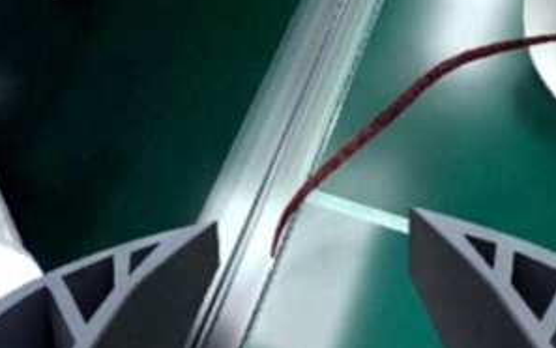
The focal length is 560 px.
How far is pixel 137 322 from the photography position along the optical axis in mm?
88

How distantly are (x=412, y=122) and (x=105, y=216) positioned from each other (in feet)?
0.553

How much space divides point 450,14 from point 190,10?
0.160 m

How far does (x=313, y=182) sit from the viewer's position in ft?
0.833

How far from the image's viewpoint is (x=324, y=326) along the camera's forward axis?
0.847 ft

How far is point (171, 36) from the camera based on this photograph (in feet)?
1.138

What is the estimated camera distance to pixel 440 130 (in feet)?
0.924

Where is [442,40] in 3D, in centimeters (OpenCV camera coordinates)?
(9.1, -7.4, 30.1)

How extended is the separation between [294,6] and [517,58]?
0.132 metres

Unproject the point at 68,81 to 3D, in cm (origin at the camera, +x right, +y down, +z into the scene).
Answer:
(-13.0, -5.8, 35.0)

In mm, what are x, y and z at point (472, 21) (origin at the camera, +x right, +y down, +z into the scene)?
(108, -85, 302)

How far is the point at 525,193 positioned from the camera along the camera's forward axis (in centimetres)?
26.1

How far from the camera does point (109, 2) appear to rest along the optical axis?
14.54 inches

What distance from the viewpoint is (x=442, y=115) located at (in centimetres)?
28.4

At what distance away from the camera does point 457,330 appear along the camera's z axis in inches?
3.87

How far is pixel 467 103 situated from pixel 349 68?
2.58 inches
